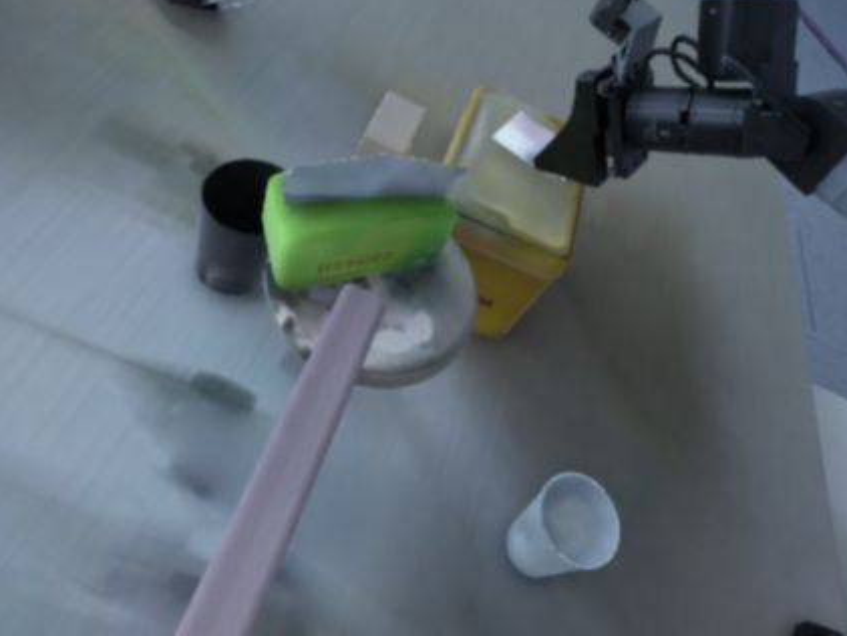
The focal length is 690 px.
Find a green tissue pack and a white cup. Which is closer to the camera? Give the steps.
Green tissue pack: at (322, 176), depth ~ 47.4 cm
White cup: at (548, 524), depth ~ 64.6 cm
Depths: 47.4 < 64.6
Closer: green tissue pack
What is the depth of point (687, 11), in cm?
153.7
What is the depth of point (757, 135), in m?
0.515
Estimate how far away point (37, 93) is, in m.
0.711
